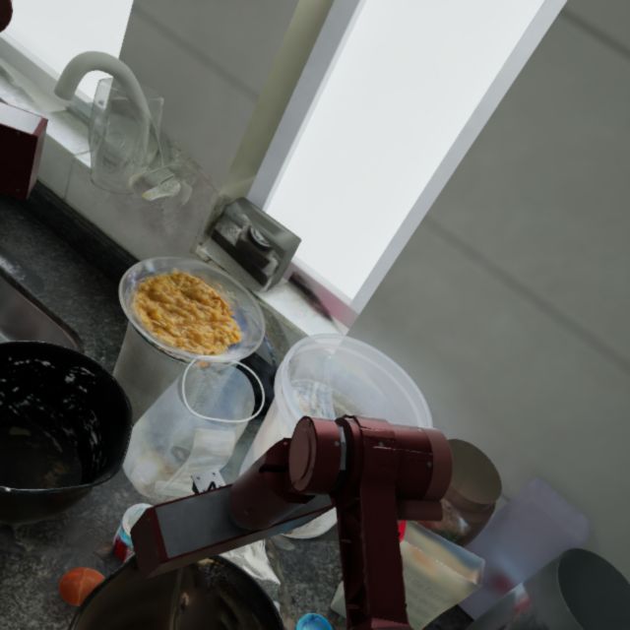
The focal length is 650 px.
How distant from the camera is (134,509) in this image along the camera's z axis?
33.65 inches

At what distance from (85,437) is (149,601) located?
25.5cm

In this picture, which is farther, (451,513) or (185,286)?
(185,286)

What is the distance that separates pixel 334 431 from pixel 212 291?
64.2 centimetres

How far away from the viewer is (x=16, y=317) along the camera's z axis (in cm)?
116.2

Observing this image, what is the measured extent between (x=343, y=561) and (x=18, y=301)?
934 millimetres

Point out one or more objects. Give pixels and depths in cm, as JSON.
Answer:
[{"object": "orange-yellow food", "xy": [198, 326], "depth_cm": 95.2}, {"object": "dark box", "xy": [268, 261], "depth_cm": 109.3}, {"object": "clear round dish", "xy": [136, 275], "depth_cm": 95.8}]

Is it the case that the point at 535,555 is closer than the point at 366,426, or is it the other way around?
the point at 366,426

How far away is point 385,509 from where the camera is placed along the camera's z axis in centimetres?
40.9

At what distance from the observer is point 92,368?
874 millimetres

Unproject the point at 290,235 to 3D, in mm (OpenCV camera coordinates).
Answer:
(-42, -136, 1111)

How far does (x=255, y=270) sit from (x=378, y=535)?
0.758 metres

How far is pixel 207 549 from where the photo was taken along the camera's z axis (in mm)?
514

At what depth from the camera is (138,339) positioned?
0.930 meters

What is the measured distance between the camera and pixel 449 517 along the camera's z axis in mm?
874

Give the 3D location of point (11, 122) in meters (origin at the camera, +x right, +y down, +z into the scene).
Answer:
(-0.313, -0.198, 0.665)

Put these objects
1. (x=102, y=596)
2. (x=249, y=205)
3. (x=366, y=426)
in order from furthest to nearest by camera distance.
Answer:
(x=249, y=205) → (x=102, y=596) → (x=366, y=426)

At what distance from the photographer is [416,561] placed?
0.831 metres
